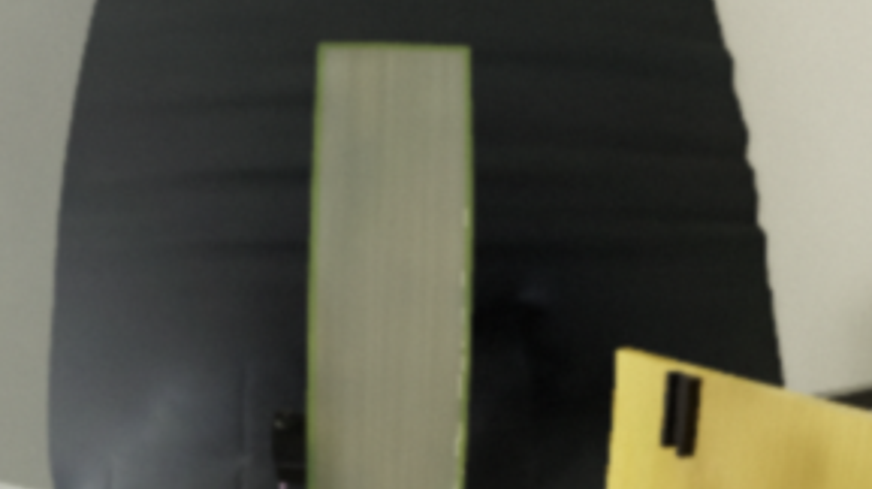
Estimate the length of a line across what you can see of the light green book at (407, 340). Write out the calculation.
Physical span ≈ 4.1 cm
Edges: (307, 338), (470, 342)
Apparent span = √((470 − 307)² + (342 − 338)²) = 163 px
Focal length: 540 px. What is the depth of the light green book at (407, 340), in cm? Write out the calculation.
Depth = focal length × physical span / apparent span = 540 × 4.1 / 163 = 13.6 cm
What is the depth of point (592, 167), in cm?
131.2
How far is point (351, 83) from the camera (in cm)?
14.0
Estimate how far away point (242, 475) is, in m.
1.235
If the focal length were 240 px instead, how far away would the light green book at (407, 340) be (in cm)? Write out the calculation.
Depth = focal length × physical span / apparent span = 240 × 4.1 / 163 = 6.0 cm
